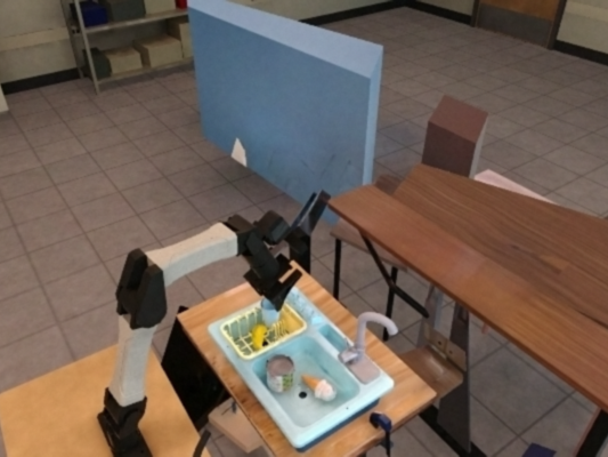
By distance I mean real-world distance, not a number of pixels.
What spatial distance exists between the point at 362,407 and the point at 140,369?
1.543ft

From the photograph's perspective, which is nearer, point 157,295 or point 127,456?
point 157,295

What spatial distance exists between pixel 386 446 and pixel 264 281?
45.5cm

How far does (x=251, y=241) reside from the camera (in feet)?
3.688

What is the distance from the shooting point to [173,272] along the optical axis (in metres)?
1.025

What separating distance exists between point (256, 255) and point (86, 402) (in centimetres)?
56.2

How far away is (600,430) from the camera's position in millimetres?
1404

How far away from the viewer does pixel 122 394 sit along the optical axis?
1.081 metres

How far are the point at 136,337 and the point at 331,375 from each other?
474 millimetres

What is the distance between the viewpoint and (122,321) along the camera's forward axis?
3.412 feet

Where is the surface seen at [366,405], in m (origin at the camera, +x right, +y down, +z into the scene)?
(0.134, 0.378, 1.158)

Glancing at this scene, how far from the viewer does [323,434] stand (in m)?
1.153

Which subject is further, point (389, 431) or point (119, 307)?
point (389, 431)

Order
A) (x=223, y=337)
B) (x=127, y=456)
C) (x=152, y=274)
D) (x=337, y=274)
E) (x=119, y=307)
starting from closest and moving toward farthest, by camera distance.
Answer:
1. (x=152, y=274)
2. (x=119, y=307)
3. (x=127, y=456)
4. (x=223, y=337)
5. (x=337, y=274)

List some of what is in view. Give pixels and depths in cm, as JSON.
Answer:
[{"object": "blue clamp", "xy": [381, 417], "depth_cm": 116.8}, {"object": "yellow dish rack", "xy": [293, 326], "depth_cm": 133.7}, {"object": "ice cream cone", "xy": [319, 389], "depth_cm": 120.7}, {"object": "blue sink", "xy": [308, 346], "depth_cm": 131.8}, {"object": "gray toy faucet spout", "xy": [389, 323], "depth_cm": 112.9}, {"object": "tin can", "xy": [277, 386], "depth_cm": 122.3}]

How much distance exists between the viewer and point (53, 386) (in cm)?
131.3

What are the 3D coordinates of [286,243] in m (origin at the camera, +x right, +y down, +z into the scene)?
(-0.040, 0.036, 1.250)

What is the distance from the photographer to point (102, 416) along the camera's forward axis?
4.047 feet
